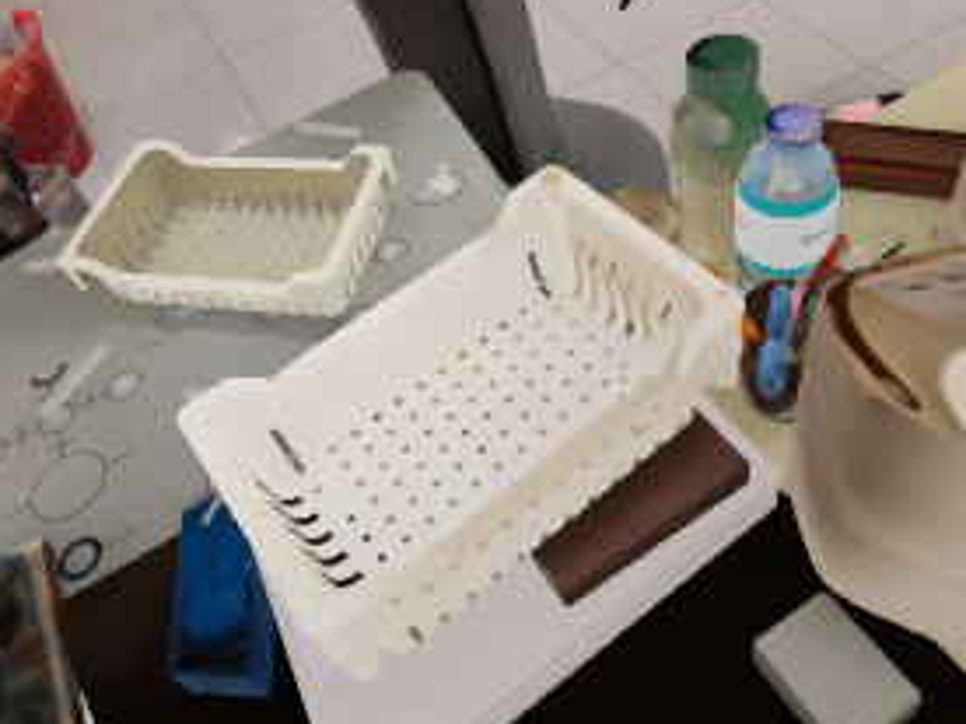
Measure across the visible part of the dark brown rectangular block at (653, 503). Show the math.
Actual size ≈ 15.3 cm
Edges: (556, 590), (727, 438)
Size in the image = √((727 − 556)² + (590 − 438)²) = 229 px
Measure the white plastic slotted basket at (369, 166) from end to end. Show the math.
Actual size ≈ 30.2 cm
Edges: (84, 222), (377, 232)
Size in the image = √((377 − 84)² + (232 − 222)²) = 293 px
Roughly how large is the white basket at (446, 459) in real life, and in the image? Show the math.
Actual size ≈ 29.7 cm
Edges: (252, 542), (647, 229)
Size in the image = √((647 − 252)² + (542 − 229)²) = 504 px
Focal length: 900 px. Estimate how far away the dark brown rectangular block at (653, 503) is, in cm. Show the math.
Depth = focal length × actual size / size in the image = 900 × 15.3 / 229 = 60.1 cm
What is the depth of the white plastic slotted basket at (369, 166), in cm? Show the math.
Depth = focal length × actual size / size in the image = 900 × 30.2 / 293 = 92.8 cm
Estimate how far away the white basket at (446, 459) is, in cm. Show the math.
Depth = focal length × actual size / size in the image = 900 × 29.7 / 504 = 53.0 cm
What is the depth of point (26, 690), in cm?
66.2
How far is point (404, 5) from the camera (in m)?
1.231
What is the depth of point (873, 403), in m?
0.444
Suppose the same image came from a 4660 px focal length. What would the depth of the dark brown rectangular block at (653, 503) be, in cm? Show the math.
Depth = focal length × actual size / size in the image = 4660 × 15.3 / 229 = 311.3 cm
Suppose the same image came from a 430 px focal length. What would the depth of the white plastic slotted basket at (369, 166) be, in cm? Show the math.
Depth = focal length × actual size / size in the image = 430 × 30.2 / 293 = 44.3 cm
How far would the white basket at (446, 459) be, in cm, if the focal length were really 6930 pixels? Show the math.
Depth = focal length × actual size / size in the image = 6930 × 29.7 / 504 = 408.4 cm
